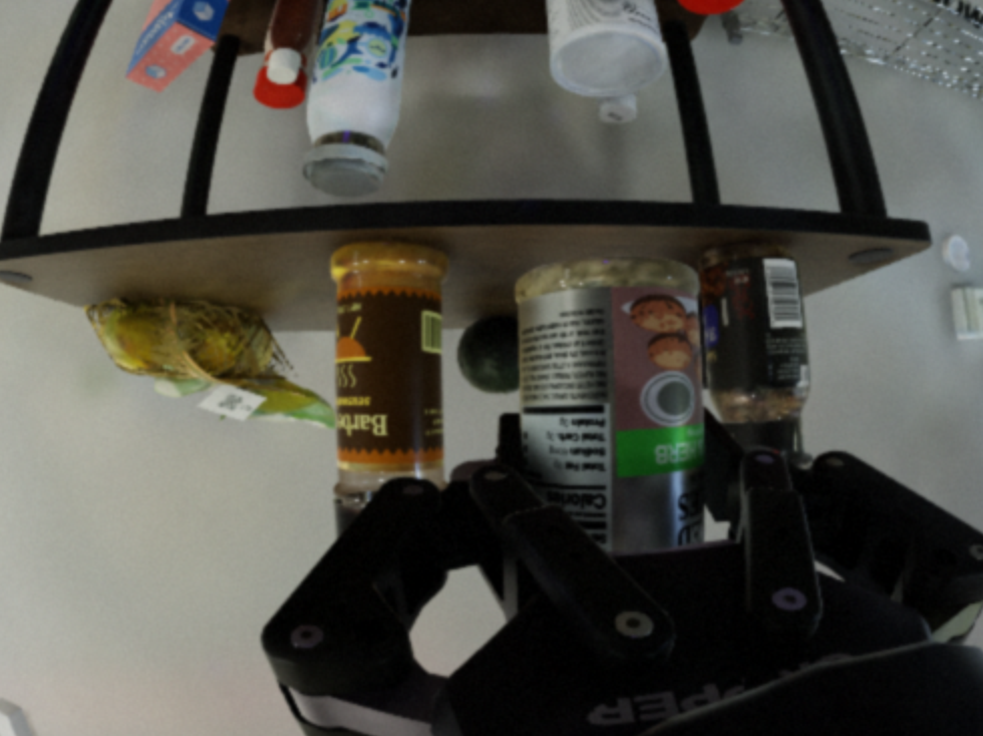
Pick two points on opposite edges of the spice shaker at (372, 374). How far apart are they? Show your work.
Real span ≈ 4.7 cm
Edges: (335, 374), (441, 374)
Apparent span = 441 − 335 = 106 px
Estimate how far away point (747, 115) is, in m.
0.69
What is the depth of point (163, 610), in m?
0.52
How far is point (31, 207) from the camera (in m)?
0.22
